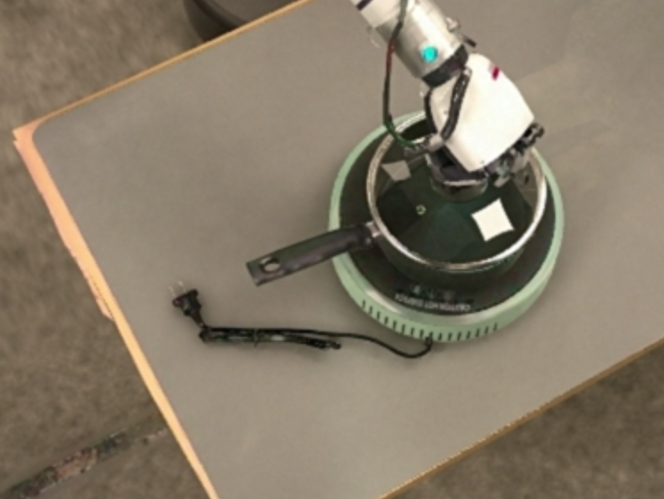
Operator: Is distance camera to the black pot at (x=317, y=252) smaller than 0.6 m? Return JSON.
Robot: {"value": false}
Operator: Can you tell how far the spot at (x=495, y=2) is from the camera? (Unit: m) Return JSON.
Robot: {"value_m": 1.65}
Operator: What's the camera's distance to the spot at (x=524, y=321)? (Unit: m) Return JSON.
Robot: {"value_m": 1.49}
